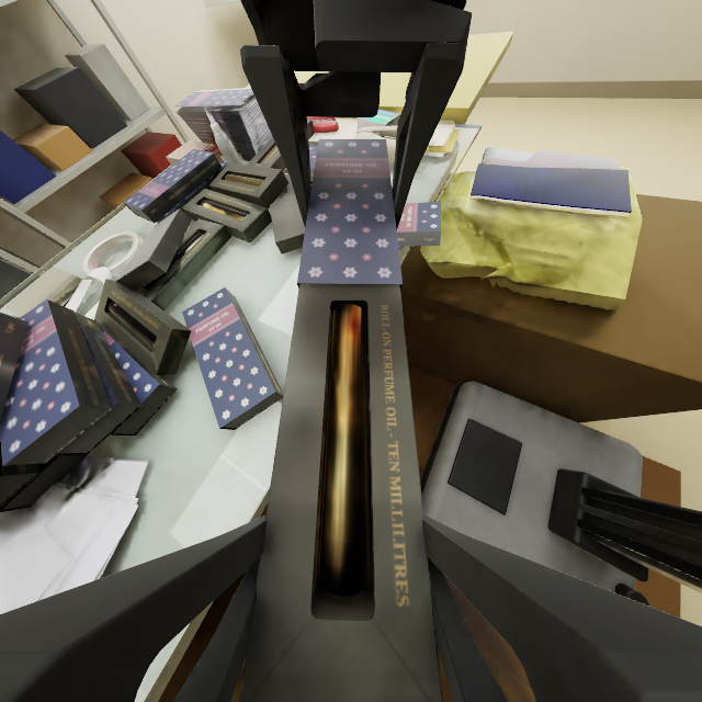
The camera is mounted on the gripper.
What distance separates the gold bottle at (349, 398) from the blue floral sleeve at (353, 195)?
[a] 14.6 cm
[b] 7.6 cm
a
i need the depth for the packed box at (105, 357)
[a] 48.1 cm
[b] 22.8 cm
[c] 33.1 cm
b
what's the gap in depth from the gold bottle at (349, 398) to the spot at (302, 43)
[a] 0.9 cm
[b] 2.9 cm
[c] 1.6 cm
b
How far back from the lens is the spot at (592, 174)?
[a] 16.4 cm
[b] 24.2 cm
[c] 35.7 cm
c
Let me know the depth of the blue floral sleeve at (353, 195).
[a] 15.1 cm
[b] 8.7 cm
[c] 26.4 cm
a
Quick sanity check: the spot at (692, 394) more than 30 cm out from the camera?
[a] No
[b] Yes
b
